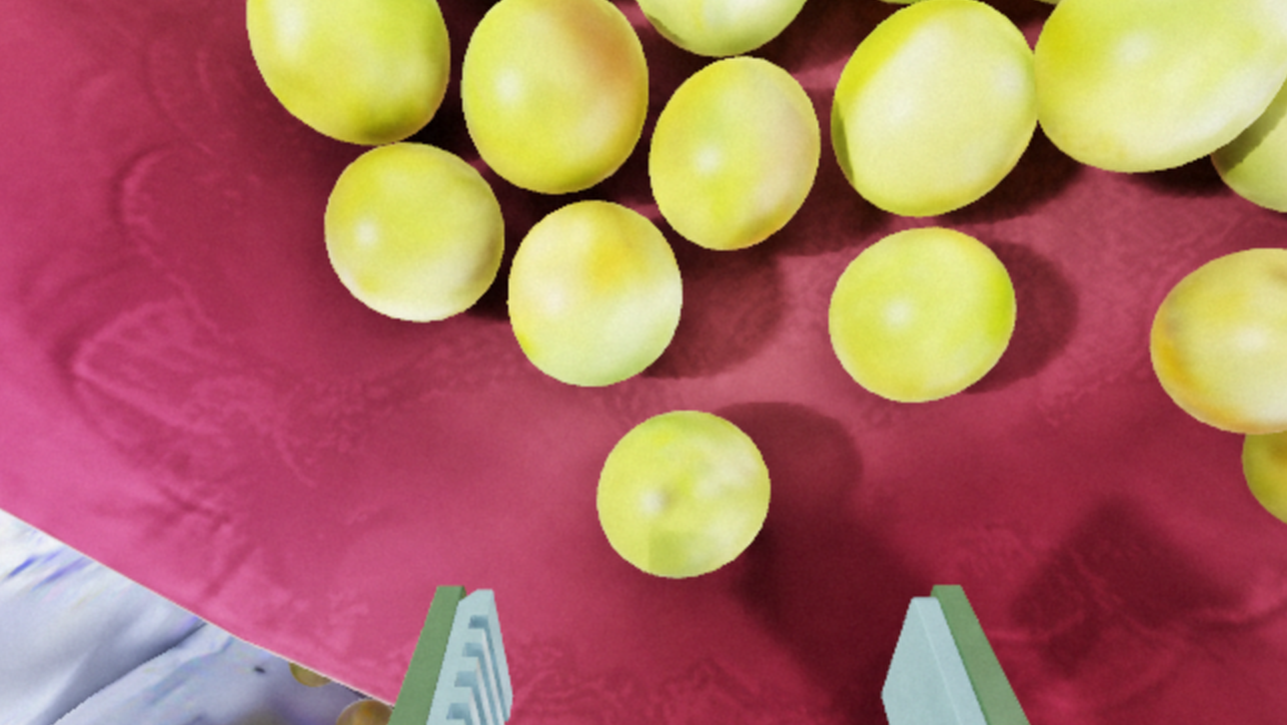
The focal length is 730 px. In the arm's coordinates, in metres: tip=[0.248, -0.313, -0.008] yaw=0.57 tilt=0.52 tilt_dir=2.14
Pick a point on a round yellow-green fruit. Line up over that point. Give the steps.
Round yellow-green fruit: at (681, 495)
Spot straight below the gripper: (685, 573)
Gap right in the picture: about -0.001 m
Gap up in the picture: about 0.016 m
Picture right, in the arm's axes = (cos(yaw), sin(yaw)) = (cos(0.57), sin(0.57)) = (0.842, 0.540)
Picture up, in the arm's axes = (-sin(yaw), cos(yaw)) = (-0.540, 0.842)
Move = gap right * picture right + gap up * picture up = -0.001 * (0.842, 0.540) + 0.016 * (-0.540, 0.842) = (-0.009, 0.013) m
New position = tip + move = (0.248, -0.313) + (-0.009, 0.013) = (0.239, -0.300) m
Distance to move = sqrt((-0.009)^2 + 0.013^2) = 0.016 m
Lined up before moving (within 0.02 m)? 0.016 < 0.02, so yes
